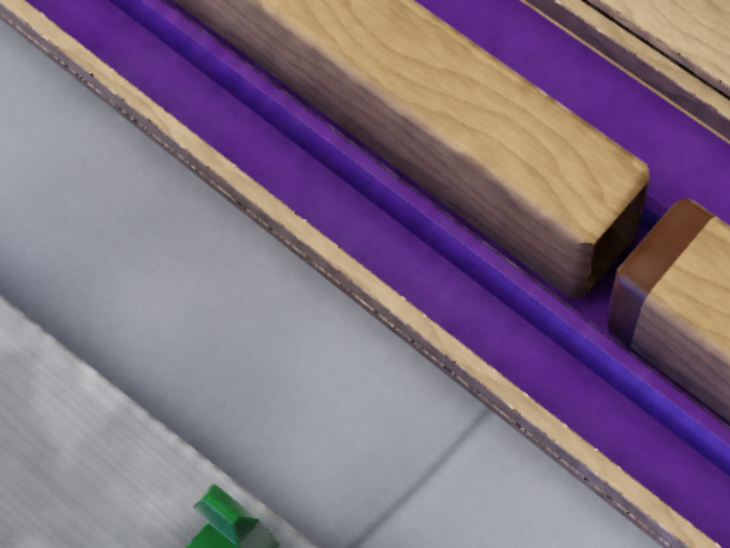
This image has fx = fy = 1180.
### Along the viewing direction, how far away is the brown wooden bar at x=343, y=28?
[A] 11.3 centimetres
[B] 23.2 centimetres
[B] 23.2 centimetres

### I want the one farther from the camera, the point at x=610, y=321 or the point at x=115, y=83.
[A] the point at x=610, y=321
[B] the point at x=115, y=83
[B] the point at x=115, y=83

### Could you estimate how far the point at x=5, y=420 is from the camera?
[A] 2.4 centimetres
[B] 10.7 centimetres
[C] 5.0 centimetres
[D] 22.7 centimetres
[D] 22.7 centimetres

### Say how much deeper the point at x=400, y=432 sits than the point at x=696, y=230.
[A] 3.2 centimetres
[B] 2.2 centimetres
[C] 1.4 centimetres
[A] 3.2 centimetres

### Give me the range from the camera to the point at x=698, y=485.
[A] 11.2 centimetres
[B] 5.6 centimetres
[C] 45.0 centimetres
[D] 22.4 centimetres
[D] 22.4 centimetres

